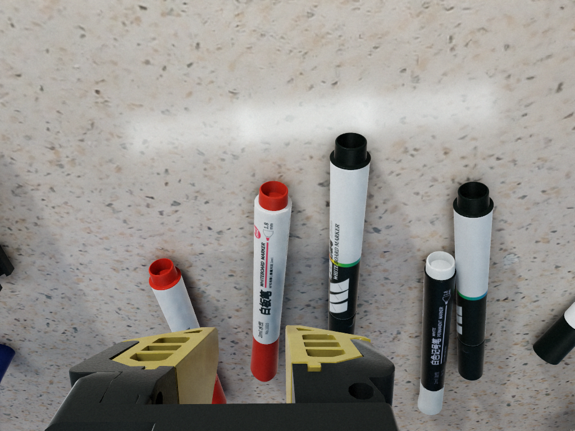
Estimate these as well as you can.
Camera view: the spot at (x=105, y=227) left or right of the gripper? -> Left.
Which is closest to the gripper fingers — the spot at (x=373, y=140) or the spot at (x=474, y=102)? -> The spot at (x=373, y=140).
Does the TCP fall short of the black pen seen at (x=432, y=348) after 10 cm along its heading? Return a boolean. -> False
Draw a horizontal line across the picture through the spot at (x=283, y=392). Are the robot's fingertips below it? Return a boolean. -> False.
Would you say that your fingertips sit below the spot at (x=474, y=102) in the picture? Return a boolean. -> True.
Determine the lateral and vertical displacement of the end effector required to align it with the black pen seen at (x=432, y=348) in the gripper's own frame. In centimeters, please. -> 9.6 cm right / 5.5 cm down.
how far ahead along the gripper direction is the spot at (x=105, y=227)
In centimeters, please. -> 6.5 cm.
